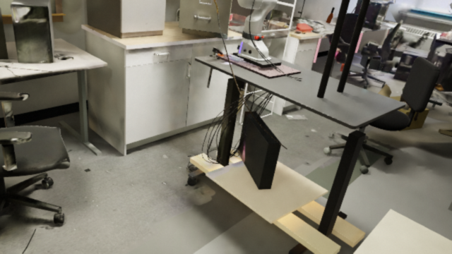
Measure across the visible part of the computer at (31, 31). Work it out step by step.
Physical size ≈ 24.3 cm
Edges: (14, 33), (52, 29)
Apparent size = √((52 - 14)² + (33 - 29)²) = 38 px
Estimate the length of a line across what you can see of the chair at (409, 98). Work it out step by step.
Physical size ≈ 61.2 cm
Edges: (387, 130), (434, 64)
Apparent size = √((434 - 387)² + (130 - 64)²) = 81 px
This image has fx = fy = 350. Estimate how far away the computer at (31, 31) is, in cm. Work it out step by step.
Distance from the camera = focal length · physical size / apparent size = 350 · 24.3 / 38 = 223.8 cm
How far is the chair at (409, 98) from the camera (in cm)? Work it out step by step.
Distance from the camera = focal length · physical size / apparent size = 350 · 61.2 / 81 = 264.4 cm
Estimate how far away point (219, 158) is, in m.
2.567
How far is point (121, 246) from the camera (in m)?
1.921
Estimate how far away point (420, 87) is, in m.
2.804
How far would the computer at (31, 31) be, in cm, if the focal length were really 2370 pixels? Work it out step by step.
Distance from the camera = focal length · physical size / apparent size = 2370 · 24.3 / 38 = 1515.6 cm
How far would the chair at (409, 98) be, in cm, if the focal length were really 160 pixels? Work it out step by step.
Distance from the camera = focal length · physical size / apparent size = 160 · 61.2 / 81 = 120.9 cm
